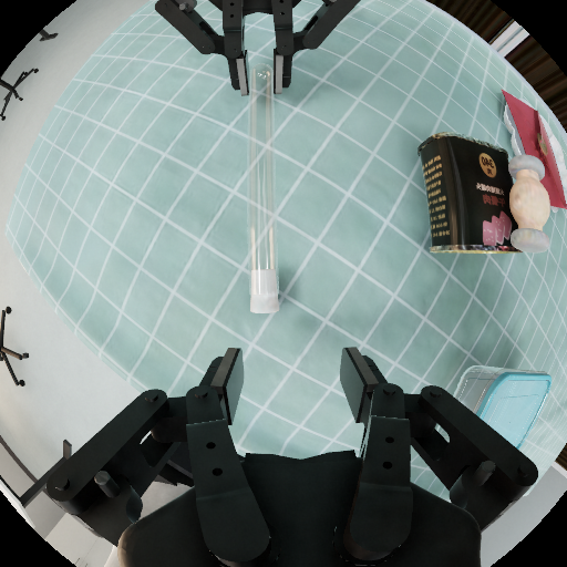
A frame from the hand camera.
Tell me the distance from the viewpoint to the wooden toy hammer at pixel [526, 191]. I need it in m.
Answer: Around 0.102 m.
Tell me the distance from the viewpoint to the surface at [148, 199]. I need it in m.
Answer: Around 0.181 m.
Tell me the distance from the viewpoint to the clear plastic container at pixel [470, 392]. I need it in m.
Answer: Around 0.164 m.
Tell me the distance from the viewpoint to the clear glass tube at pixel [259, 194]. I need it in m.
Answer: Around 0.148 m.
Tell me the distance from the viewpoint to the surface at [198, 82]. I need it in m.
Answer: Around 0.171 m.
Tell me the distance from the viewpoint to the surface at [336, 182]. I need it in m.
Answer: Around 0.181 m.
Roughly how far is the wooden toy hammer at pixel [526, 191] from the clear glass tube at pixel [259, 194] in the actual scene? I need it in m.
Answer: Around 0.197 m.
